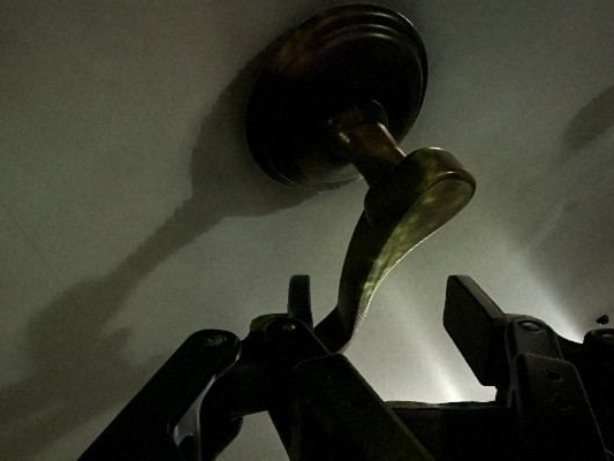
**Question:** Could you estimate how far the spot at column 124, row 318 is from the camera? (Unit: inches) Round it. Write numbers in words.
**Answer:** Eight inches.

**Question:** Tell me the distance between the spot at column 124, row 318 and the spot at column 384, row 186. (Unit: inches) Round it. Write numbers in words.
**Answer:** Six inches.

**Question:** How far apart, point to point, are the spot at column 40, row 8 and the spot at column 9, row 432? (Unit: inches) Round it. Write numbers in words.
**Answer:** Nine inches.

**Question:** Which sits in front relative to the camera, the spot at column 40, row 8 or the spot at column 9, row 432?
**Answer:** The spot at column 40, row 8.

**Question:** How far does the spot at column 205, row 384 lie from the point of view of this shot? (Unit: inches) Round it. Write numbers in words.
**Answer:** Four inches.

